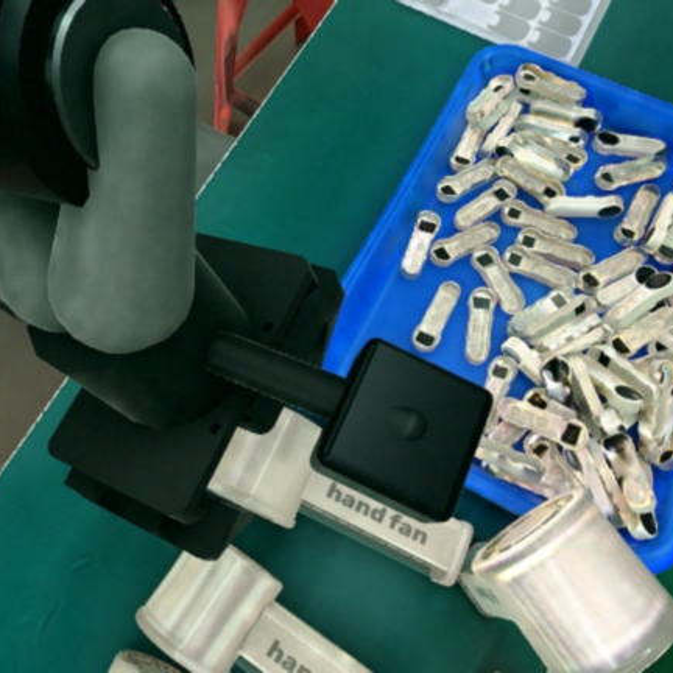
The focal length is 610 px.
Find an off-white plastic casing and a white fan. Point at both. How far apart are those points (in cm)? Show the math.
Off-white plastic casing: pixel (516, 108), depth ~ 46.6 cm
White fan: pixel (550, 580), depth ~ 22.9 cm
Gap across the image ~ 27.6 cm
Depth gap = 46.6 - 22.9 = 23.7 cm
Straight-line distance = sqrt(gap across the image**2 + depth gap**2) = sqrt(27.6**2 + 23.7**2) = 36.4 cm
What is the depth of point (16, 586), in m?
0.36
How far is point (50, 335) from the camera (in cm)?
18.1
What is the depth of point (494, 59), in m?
0.48
